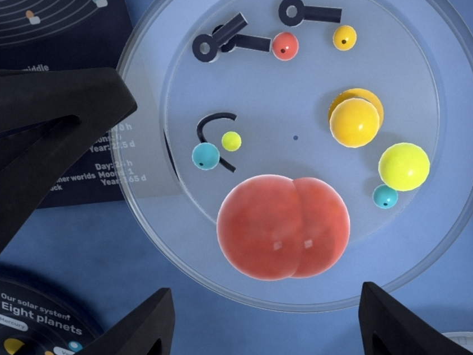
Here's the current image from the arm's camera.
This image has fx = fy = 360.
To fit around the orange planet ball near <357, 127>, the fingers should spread 1.7 cm.
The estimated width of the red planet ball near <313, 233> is 4.9 cm.
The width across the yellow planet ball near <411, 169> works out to 1.8 cm.
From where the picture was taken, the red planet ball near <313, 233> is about 12.6 cm away.
